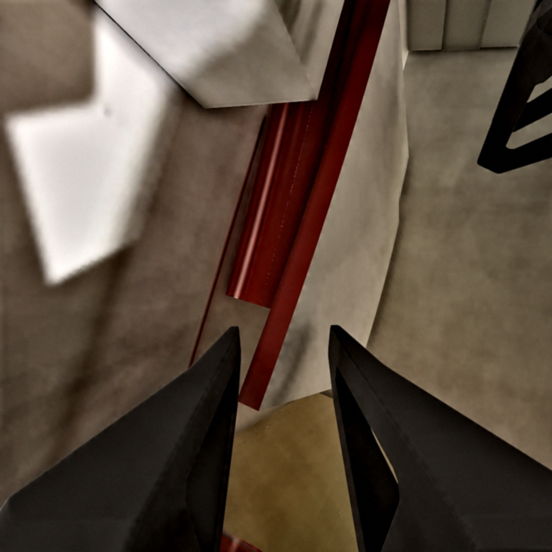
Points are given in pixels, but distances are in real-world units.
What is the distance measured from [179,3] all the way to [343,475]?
200mm

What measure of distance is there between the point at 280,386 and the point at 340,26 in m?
0.142

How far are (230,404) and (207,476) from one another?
0.020m

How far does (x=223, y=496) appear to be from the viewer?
8.7 cm

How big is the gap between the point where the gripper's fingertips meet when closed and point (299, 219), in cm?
4.9

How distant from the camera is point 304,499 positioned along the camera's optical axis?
13.8 cm

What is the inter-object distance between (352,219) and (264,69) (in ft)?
0.229

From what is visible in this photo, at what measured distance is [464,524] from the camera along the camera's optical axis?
37 mm

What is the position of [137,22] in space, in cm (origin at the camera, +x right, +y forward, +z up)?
(-3.1, 7.1, 5.7)

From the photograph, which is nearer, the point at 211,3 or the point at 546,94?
the point at 211,3

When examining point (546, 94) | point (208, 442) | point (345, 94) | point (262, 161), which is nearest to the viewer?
point (208, 442)

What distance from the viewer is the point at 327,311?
135 mm

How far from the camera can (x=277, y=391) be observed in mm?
105

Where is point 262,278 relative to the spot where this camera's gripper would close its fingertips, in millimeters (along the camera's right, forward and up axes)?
(-9, 17, 22)

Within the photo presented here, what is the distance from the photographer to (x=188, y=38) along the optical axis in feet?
0.246

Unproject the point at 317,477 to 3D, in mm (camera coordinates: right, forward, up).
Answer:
(21, 158, -101)

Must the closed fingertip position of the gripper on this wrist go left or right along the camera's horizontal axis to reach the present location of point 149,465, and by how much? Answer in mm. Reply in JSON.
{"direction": "left", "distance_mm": 22}

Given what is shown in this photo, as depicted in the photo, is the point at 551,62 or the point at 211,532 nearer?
the point at 211,532

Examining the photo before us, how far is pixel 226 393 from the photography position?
100 millimetres

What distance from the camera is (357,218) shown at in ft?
0.467

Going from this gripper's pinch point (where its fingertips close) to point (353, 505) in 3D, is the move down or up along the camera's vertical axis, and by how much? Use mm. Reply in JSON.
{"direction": "down", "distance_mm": 40}

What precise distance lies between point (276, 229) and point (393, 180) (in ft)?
0.414

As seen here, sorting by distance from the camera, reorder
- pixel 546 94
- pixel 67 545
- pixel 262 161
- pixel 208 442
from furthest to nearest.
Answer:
1. pixel 546 94
2. pixel 262 161
3. pixel 208 442
4. pixel 67 545

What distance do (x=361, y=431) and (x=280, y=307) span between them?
4.3cm

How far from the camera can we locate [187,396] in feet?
0.214

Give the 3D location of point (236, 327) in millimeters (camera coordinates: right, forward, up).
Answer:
(-13, 109, -18)

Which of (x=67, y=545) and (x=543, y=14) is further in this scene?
(x=543, y=14)
